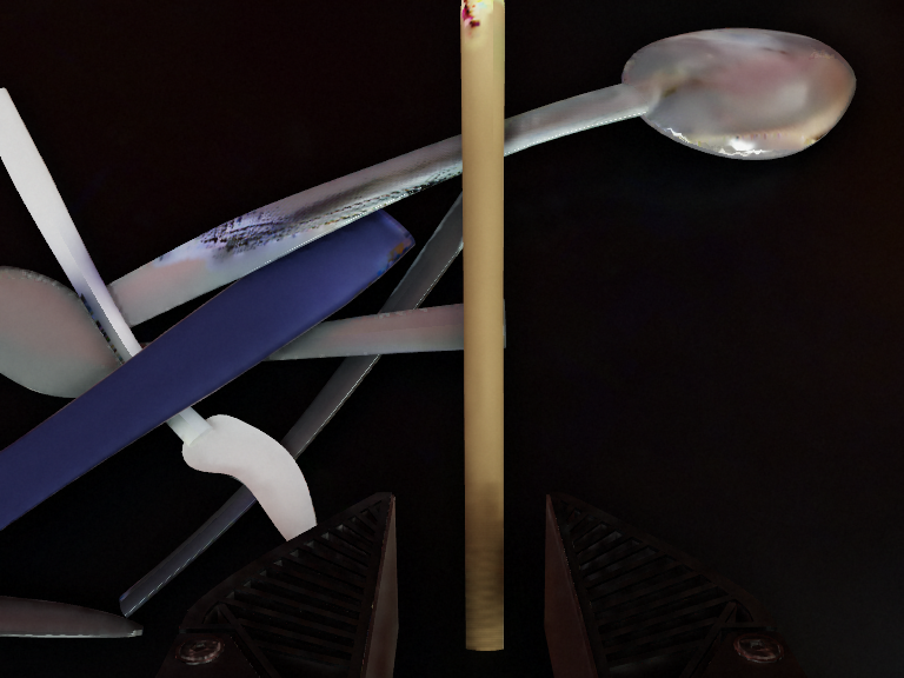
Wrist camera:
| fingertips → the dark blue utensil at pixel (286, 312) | 6 cm |
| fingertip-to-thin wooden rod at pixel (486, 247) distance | 6 cm |
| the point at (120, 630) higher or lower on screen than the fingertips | Lower |
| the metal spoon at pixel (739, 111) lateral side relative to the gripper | Right |
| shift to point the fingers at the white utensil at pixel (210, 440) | 5 cm to the left, 1 cm up |
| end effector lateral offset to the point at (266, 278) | 4 cm to the left |
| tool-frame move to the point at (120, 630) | 7 cm to the left, 2 cm down, 1 cm forward |
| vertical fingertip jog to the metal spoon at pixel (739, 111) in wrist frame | 8 cm up |
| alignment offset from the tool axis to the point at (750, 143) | 6 cm to the right, 7 cm up |
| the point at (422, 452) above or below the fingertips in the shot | Above |
